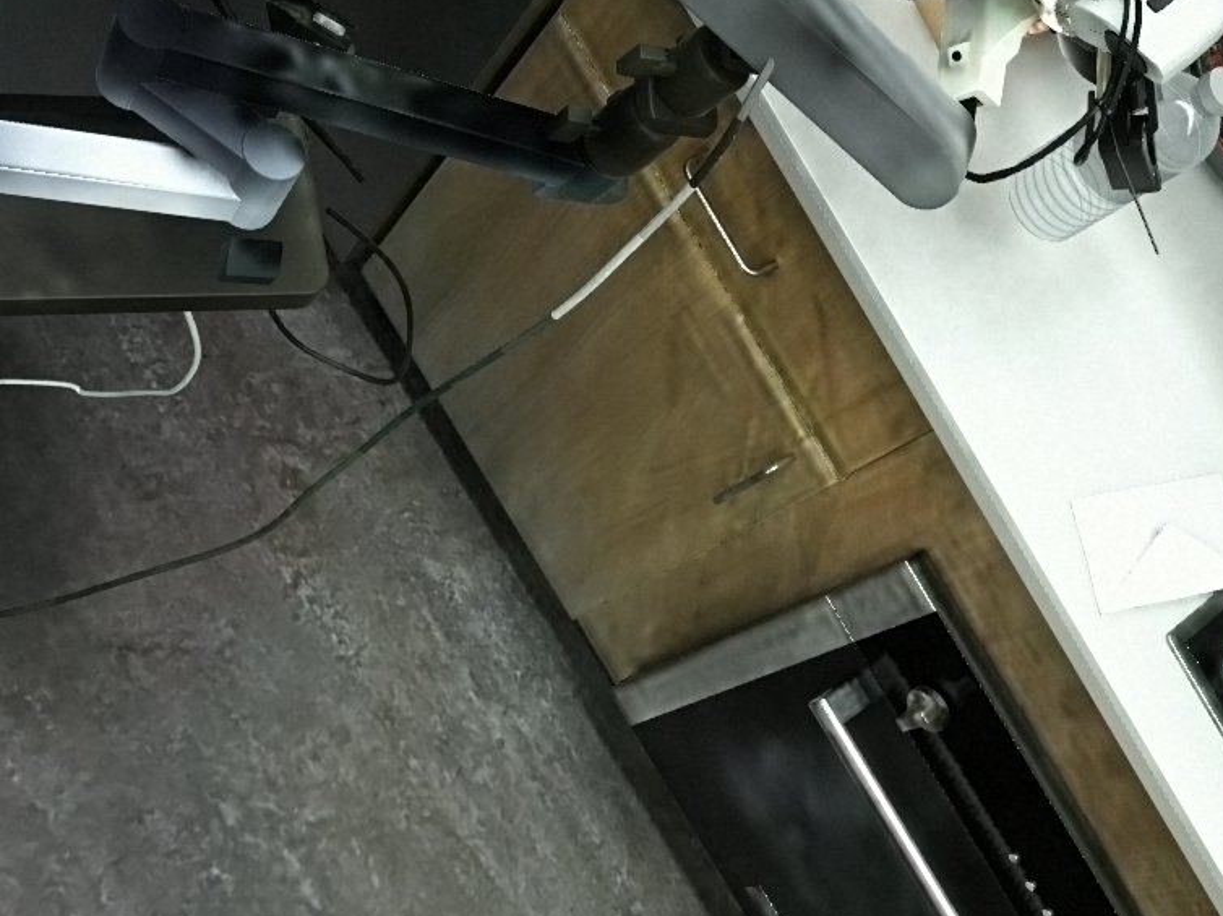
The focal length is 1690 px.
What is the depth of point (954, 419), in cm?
124.5
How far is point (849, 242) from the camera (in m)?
1.239
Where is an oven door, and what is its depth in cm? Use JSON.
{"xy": [793, 701], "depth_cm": 158.0}
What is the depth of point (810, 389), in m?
1.380
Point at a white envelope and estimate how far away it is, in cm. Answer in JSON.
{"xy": [1152, 540], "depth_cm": 130.9}
